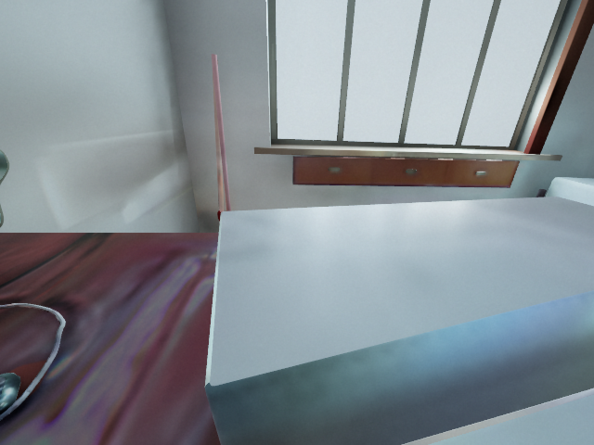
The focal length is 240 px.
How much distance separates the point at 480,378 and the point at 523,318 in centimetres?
3.0

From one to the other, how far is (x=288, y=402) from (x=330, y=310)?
0.027 meters

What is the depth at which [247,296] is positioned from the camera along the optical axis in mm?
85

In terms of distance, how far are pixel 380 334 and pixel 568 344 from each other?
0.102m

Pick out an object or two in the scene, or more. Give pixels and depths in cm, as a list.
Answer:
- white cable [44,368]: 19.2 cm

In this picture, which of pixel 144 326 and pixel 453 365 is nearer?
pixel 453 365

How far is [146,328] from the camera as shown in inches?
9.36

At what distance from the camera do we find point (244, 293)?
0.086 metres

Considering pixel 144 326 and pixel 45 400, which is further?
pixel 144 326

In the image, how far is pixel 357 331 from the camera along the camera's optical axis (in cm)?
7.1

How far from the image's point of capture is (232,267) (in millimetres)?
100

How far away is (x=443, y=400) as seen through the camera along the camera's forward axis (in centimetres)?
8.9

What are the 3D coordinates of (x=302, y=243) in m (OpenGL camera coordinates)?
(0.003, -0.011, -0.119)

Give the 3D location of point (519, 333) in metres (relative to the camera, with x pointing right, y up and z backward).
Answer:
(0.081, -0.041, -0.083)

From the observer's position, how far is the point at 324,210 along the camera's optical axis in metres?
0.159

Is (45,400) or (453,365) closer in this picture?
(453,365)

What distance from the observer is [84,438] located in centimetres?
16.0

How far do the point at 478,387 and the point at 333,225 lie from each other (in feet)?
0.310
